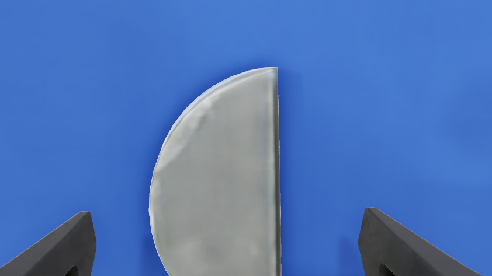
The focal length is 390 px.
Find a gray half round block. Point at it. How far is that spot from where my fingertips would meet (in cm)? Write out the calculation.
Where the fingertips would meet: pixel (225, 226), depth ≈ 11.4 cm
Gray half round block: pixel (226, 172), depth ≈ 14.3 cm
Ahead = object depth - fingertip depth = 14.3 - 11.4 = 2.9 cm
Right of the fingertips ≈ 0.1 cm
Down from the fingertips ≈ -1.1 cm
Total distance = sqrt(ahead^2 + right^2 + down^2) = sqrt(2.9^2 + 0.1^2 + (-1.1)^2) = 3.1 cm
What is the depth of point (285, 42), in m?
0.162
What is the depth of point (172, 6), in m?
0.159
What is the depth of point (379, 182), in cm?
16.7
